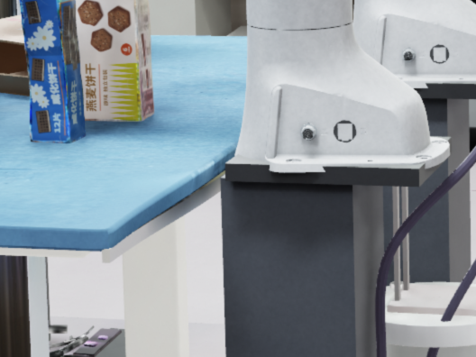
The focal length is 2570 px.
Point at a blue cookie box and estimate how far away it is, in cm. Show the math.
Pixel: (51, 49)
Opposite edges: (25, 50), (78, 46)
Size in pixels = √((78 - 25)² + (50 - 46)²) = 53 px
Actual size ≈ 6.0 cm
Distance = focal length × actual size / size in pixels = 2570 × 6.0 / 53 = 290.9 cm
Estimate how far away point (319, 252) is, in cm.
264.2
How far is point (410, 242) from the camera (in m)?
3.13
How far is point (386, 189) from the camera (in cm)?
313.3
